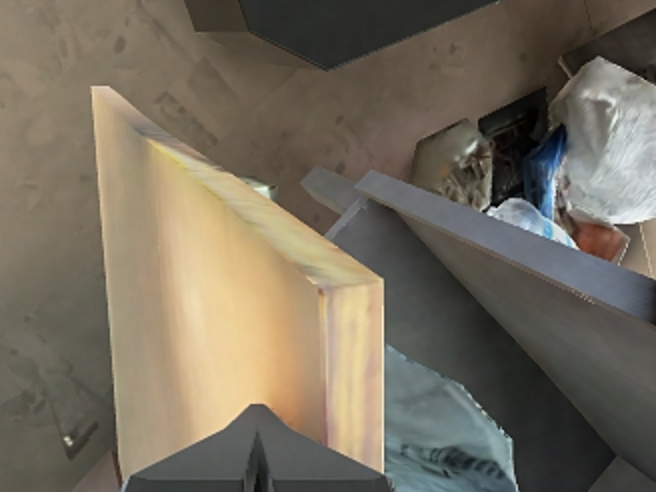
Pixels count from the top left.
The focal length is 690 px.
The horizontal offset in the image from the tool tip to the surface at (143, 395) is seven centimetres to the left.
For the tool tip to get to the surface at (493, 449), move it nineteen centimetres to the right, twenty-three centimetres down and thirty-four centimetres forward.
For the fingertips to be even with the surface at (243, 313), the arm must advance two centimetres.
